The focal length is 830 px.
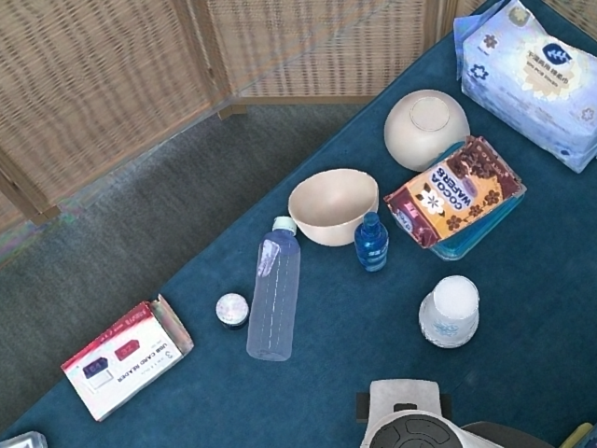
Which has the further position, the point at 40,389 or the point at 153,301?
the point at 40,389

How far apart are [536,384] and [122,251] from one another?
115.8 centimetres

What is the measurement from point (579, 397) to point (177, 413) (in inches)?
19.48

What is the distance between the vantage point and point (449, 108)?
43.41 inches

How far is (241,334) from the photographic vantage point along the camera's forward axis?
1066mm

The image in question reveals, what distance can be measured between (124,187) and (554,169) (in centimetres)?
115.8

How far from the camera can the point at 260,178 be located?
1.973m

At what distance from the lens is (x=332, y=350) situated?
1.051 m

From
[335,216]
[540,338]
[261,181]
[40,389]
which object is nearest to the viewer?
[540,338]

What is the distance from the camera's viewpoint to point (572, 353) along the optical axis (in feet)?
3.377

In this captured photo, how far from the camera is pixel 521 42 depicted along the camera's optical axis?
1.094 meters

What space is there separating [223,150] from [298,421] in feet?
3.560

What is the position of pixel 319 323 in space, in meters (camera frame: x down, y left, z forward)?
(0.128, -0.027, 1.064)

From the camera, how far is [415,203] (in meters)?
1.026

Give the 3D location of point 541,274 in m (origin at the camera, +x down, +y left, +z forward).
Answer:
(0.065, -0.313, 1.068)

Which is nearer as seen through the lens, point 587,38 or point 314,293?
point 314,293

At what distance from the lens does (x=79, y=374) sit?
41.13 inches
